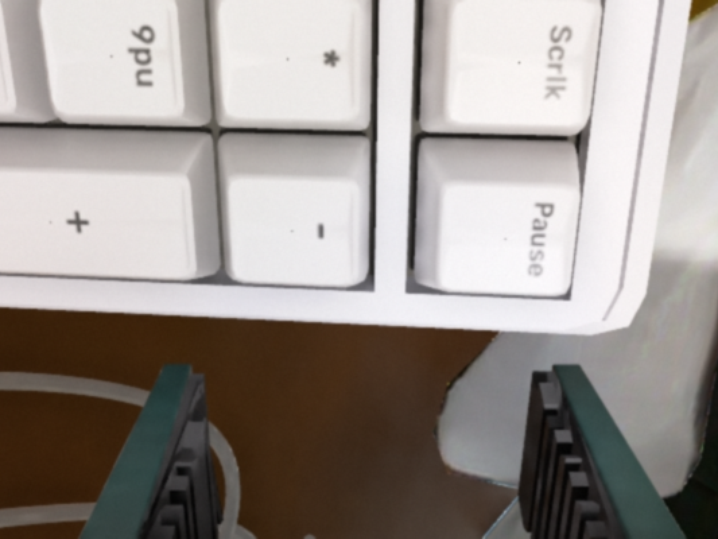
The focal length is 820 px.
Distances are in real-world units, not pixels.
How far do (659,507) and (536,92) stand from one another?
0.159 ft

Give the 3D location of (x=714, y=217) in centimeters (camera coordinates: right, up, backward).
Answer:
(8.3, 1.2, -19.3)

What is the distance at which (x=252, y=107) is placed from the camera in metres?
0.089

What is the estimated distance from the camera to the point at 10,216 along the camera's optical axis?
9.8cm

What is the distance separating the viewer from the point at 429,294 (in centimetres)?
10.4

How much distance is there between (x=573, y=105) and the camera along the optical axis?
0.086 m

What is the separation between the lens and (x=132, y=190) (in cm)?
9.5

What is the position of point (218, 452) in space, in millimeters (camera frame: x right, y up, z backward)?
(-42, -55, -246)

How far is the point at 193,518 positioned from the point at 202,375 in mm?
22

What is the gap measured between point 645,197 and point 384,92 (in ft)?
0.110

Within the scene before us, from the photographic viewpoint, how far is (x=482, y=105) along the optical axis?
87 mm

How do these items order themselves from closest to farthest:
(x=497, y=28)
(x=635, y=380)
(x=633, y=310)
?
1. (x=497, y=28)
2. (x=633, y=310)
3. (x=635, y=380)

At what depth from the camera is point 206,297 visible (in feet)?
0.350

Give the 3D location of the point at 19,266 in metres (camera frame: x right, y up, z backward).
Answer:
(-0.042, 0.000, -0.099)

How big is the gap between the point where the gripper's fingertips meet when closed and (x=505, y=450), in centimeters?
14.7

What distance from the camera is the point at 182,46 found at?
0.292ft

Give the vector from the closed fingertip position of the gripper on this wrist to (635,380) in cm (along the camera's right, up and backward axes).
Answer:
(7.6, -0.6, -10.6)

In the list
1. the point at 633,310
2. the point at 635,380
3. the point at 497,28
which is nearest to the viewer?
the point at 497,28

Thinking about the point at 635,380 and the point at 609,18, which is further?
the point at 635,380

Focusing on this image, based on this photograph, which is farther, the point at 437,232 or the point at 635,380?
the point at 635,380

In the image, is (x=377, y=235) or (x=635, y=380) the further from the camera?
(x=635, y=380)

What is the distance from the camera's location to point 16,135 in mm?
100

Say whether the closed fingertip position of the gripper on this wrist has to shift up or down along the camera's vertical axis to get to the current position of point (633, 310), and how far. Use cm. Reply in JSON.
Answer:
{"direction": "up", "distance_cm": 2.0}

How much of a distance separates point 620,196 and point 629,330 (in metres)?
0.139

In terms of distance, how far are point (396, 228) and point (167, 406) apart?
0.040 meters

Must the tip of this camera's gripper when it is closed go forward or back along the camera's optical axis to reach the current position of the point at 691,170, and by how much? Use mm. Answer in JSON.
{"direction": "forward", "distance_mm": 68}
